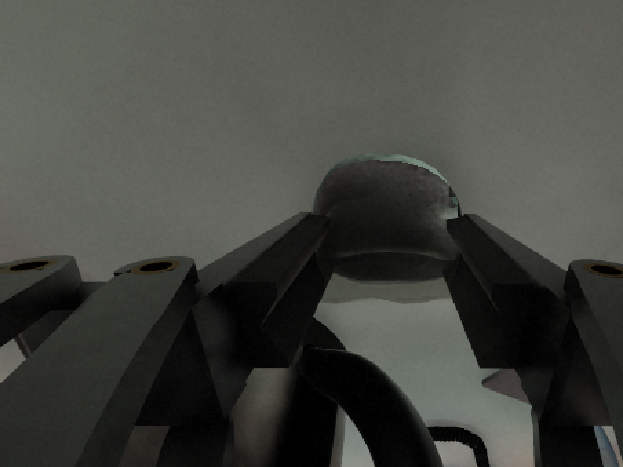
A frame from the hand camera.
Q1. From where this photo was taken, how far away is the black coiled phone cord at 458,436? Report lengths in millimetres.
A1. around 226 mm

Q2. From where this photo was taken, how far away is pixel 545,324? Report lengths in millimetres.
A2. around 41 mm

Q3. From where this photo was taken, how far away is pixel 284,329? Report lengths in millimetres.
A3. around 68 mm

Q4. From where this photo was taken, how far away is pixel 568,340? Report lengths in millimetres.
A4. around 35 mm

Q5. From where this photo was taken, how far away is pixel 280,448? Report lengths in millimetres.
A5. around 118 mm

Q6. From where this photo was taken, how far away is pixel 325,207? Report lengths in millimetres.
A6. around 115 mm

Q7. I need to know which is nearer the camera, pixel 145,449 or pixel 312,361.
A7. pixel 145,449

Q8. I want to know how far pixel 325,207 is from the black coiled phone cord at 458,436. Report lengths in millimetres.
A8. around 253 mm

